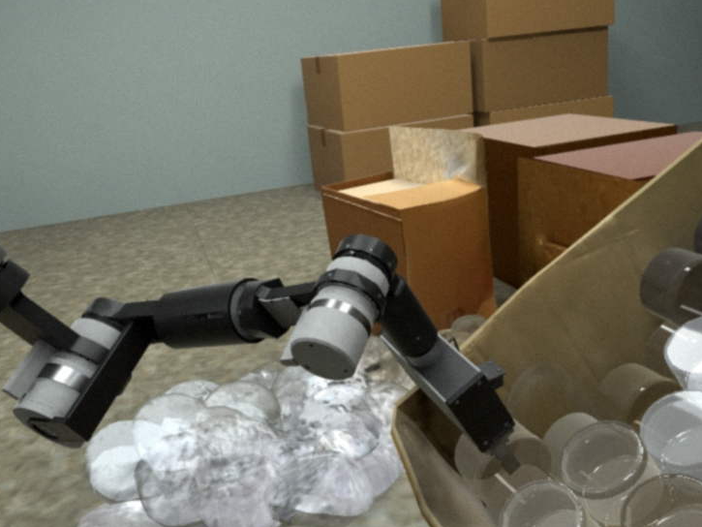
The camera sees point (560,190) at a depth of 1.32 m.
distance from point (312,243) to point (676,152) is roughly 1.28 m
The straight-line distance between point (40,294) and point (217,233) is 0.70 m.
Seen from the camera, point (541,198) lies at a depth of 1.38 m.
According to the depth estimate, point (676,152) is 1.32 m from the camera.
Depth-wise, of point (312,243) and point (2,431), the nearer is point (2,431).
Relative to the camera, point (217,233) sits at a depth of 2.60 m.
